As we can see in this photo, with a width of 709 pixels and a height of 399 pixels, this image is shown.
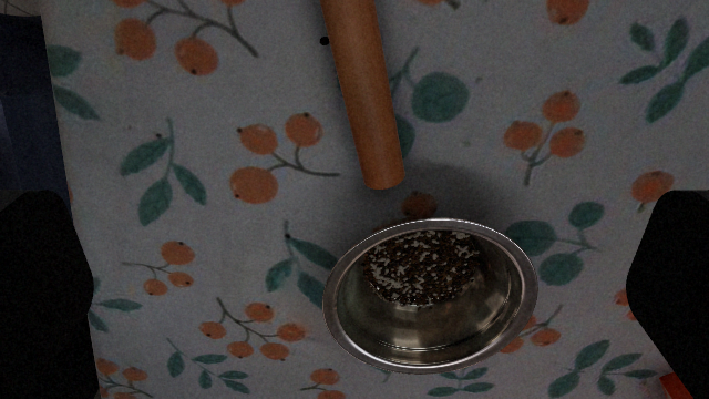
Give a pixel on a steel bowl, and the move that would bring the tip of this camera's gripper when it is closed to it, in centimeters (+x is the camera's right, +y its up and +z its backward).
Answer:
(408,341), offset (3.8, -9.9, -25.3)

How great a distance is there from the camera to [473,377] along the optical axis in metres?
0.395

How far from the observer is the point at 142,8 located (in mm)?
235

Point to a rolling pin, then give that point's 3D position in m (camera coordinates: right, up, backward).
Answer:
(378, 142), at (0.013, 0.031, -0.248)

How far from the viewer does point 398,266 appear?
1.057ft

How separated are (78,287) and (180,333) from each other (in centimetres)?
32.2

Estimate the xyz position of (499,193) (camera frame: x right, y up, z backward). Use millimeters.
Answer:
(94, 4, -297)

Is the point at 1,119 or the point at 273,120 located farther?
the point at 1,119

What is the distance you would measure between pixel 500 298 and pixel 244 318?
192 mm

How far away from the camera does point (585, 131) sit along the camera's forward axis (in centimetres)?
27.5

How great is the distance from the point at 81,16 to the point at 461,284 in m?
0.286

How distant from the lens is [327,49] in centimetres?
24.7

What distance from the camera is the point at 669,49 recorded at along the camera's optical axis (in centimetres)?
25.0

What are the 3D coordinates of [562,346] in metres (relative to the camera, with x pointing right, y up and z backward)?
(0.171, -0.121, -0.375)

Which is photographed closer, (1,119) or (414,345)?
(414,345)

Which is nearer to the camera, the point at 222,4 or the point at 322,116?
the point at 222,4

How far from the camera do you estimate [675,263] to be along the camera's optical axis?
0.062 metres

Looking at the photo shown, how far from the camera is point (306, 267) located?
0.328 meters

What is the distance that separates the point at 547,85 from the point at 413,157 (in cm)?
8.6
